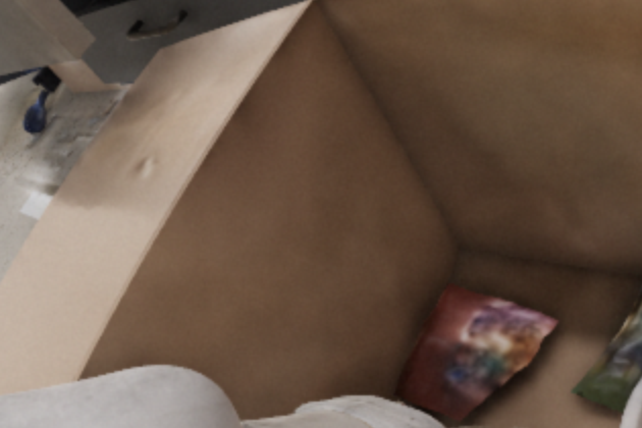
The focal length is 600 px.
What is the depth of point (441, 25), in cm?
30.6
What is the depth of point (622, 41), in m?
0.262
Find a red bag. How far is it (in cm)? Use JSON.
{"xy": [451, 363], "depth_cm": 43.3}
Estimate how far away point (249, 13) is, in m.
0.595
